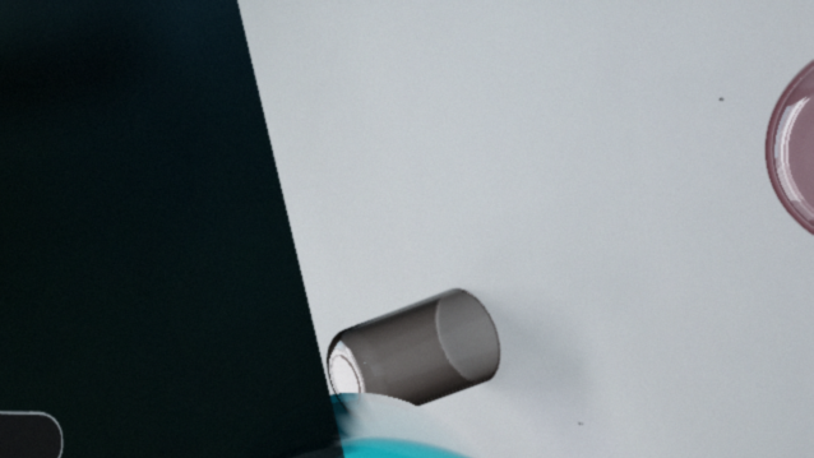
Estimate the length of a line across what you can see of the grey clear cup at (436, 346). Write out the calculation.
Real span ≈ 11.6 cm
Edges: (331, 385), (494, 325)
Apparent span = sqrt((494 - 331)^2 + (385 - 325)^2) = 174 px
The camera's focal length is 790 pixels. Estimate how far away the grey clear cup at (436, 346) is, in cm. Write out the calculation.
Depth = focal length * real span / apparent span = 790 * 11.6 / 174 = 52.7 cm
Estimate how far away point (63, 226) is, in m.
1.690
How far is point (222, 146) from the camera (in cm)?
185.6
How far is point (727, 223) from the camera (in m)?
0.367
